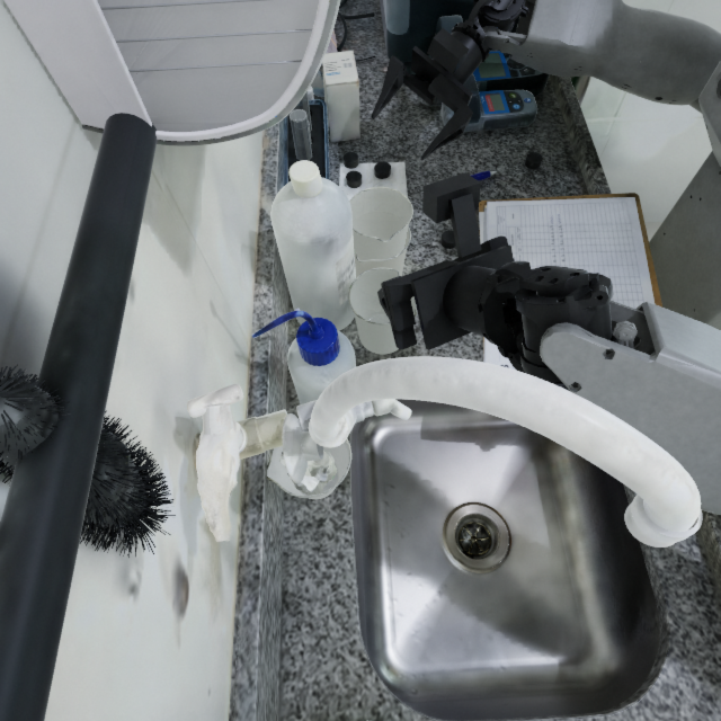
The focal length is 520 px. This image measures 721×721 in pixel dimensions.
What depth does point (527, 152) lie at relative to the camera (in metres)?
0.847

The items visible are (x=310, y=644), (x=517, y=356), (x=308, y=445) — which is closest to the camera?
(x=308, y=445)

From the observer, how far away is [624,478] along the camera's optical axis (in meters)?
0.174

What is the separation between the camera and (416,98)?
917 millimetres

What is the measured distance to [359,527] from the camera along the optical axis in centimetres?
67.8

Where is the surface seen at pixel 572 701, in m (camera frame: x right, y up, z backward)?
(0.233, -0.374, -0.571)

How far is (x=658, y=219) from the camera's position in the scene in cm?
189.3

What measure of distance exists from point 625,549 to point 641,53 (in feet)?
2.147

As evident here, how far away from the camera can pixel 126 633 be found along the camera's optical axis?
27.2cm

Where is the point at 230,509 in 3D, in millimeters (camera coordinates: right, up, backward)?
(-117, -134, -467)

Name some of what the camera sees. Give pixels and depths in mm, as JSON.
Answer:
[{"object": "white tap spout", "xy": [606, 441], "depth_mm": 169}, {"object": "black bottle brush", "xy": [122, 497], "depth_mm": 223}, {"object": "white cardboard box", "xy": [346, 105], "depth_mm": 817}, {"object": "white wall tap", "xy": [249, 434], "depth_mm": 390}]

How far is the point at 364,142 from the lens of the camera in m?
0.871

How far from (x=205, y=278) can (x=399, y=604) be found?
0.495 metres

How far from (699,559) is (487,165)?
2.025 feet

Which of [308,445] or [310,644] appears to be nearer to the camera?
[308,445]

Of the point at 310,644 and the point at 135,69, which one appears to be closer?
the point at 135,69

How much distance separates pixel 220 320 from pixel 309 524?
0.848 feet

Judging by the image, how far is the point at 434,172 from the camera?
833mm
